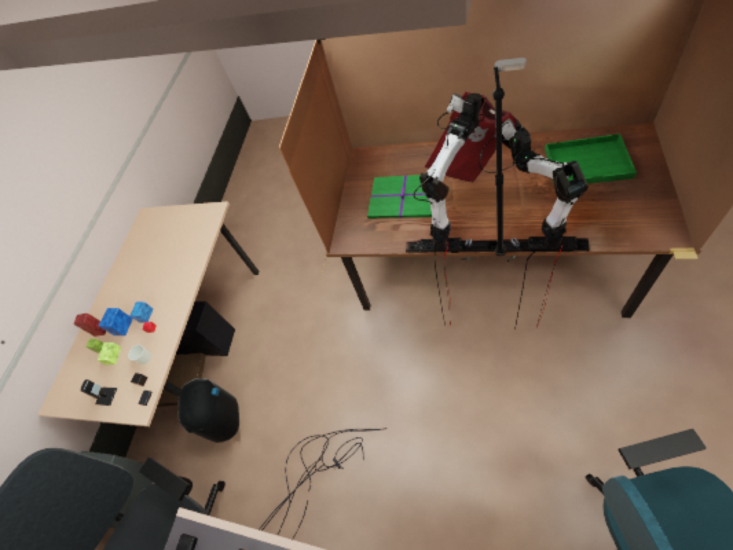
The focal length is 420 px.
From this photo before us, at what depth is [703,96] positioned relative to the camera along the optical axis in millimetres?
1788

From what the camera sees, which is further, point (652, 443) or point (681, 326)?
point (681, 326)

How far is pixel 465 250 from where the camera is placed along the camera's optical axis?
206.2cm

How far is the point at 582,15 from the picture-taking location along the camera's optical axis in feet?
6.144

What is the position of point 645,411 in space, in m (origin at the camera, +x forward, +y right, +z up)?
(2.244, 1.421, -0.699)

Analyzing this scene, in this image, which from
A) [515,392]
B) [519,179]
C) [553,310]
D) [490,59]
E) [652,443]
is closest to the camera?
[652,443]

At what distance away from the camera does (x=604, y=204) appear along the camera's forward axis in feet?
6.754

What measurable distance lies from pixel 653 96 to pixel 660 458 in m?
1.674

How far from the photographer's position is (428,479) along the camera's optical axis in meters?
2.261

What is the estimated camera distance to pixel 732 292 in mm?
2486

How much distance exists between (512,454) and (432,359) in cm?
65.7

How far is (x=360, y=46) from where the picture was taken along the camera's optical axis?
2.091 metres

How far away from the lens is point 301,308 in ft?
9.838

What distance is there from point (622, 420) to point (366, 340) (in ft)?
4.743

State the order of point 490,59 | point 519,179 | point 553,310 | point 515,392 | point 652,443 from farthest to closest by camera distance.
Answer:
point 553,310 → point 515,392 → point 519,179 → point 490,59 → point 652,443

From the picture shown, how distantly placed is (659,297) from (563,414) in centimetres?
92.4

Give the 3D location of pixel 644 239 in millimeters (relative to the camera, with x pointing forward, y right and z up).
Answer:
(1919, 1209, 153)

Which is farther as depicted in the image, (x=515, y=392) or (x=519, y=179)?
(x=515, y=392)

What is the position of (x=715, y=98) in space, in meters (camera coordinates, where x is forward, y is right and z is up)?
(1.699, 1.335, 0.678)

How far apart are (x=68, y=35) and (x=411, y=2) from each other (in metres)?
0.643

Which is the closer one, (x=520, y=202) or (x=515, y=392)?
(x=520, y=202)

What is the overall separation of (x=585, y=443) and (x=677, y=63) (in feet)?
6.079

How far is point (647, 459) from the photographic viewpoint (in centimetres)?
153.8
